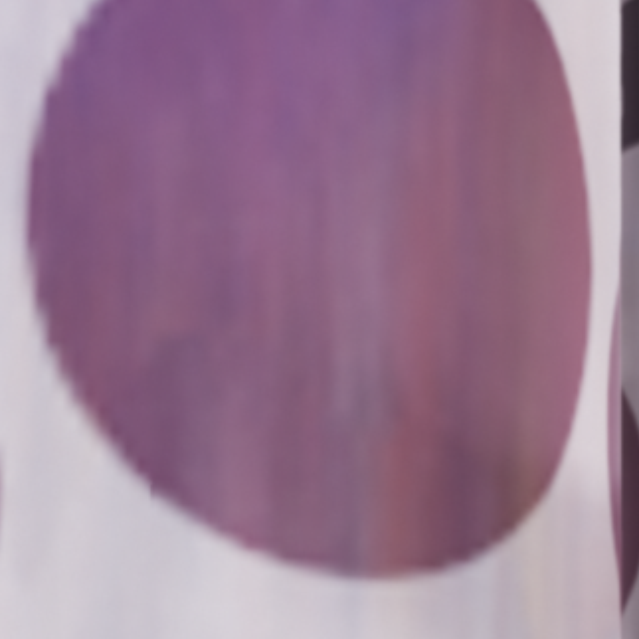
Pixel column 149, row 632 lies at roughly 9 cm from the camera.
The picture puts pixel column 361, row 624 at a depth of 9 cm.
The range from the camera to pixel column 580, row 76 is 11 cm.
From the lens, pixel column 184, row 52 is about 9 cm away.
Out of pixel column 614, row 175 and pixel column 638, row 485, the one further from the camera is pixel column 638, row 485.
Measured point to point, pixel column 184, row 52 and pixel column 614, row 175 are 3 cm apart.
